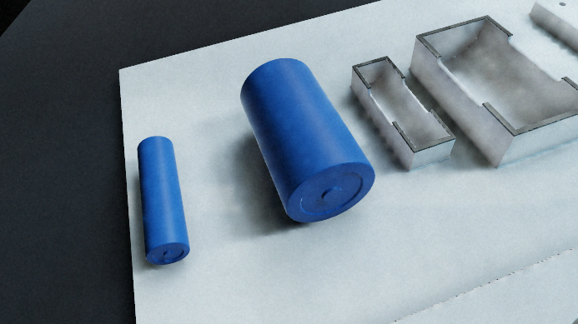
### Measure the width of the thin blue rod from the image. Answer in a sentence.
From the image, the width of the thin blue rod is estimated at 14 millimeters.

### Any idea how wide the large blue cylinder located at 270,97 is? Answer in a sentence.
The width of the large blue cylinder located at 270,97 is 32 millimeters.

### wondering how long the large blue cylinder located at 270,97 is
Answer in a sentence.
In the real world, the longest dimension of the large blue cylinder located at 270,97 is about 65 millimeters.

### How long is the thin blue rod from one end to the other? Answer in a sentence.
The actual length of the thin blue rod is close to 51 millimeters.

